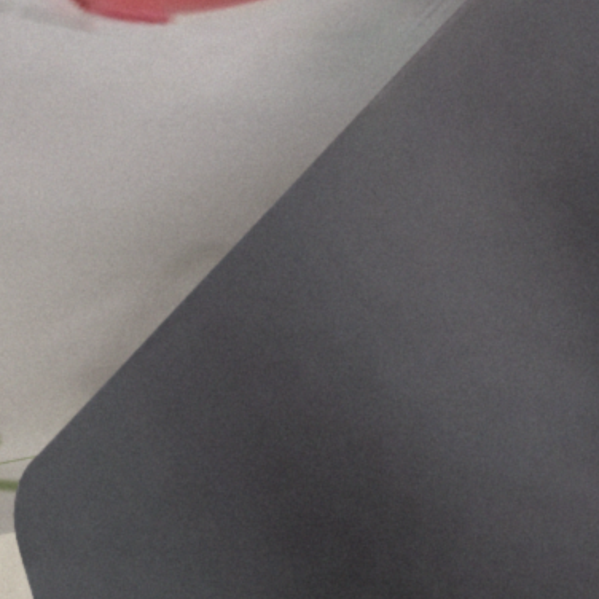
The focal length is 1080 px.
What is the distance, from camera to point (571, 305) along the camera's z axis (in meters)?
0.265

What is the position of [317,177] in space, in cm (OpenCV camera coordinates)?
(0.6, -3.7, 32.9)

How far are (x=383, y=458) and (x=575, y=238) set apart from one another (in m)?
0.088

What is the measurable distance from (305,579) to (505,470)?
0.083m

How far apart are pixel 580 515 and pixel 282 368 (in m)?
0.111

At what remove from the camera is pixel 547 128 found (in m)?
0.270

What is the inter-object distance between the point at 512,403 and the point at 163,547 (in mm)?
154

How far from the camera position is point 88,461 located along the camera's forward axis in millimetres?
413

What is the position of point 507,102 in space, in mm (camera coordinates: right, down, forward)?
(55, -52, 279)

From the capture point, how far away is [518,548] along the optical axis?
277 mm

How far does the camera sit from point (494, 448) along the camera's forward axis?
28.2 cm

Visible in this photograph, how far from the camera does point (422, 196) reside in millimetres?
299

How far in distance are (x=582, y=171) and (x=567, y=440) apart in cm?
6.7

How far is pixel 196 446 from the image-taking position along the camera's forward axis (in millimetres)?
369

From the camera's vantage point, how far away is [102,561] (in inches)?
15.98

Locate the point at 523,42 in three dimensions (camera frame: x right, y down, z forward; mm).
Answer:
(59, -68, 275)

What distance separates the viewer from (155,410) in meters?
0.385
